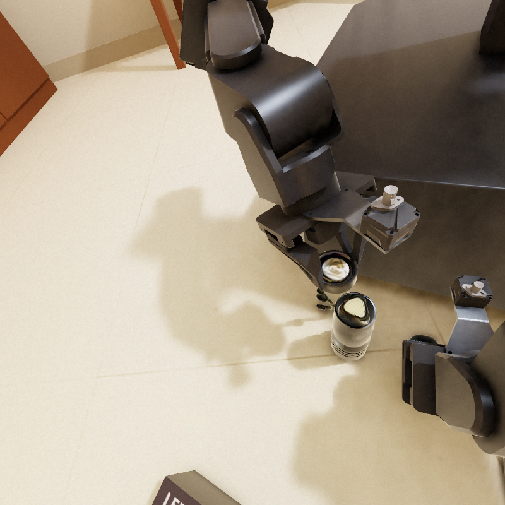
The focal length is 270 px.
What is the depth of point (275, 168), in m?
0.204
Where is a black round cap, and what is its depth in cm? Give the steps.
Location: (333, 261)
Edges: (337, 250), (341, 292)
Size in pixels = √((341 - 337)² + (292 - 250)²) = 42 px
True size ≈ 5.0 cm
Depth = focal length · true size / size in pixels = 270 · 5.0 / 42 = 32.1 cm
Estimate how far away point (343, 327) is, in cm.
32.9
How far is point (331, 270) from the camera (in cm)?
30.0
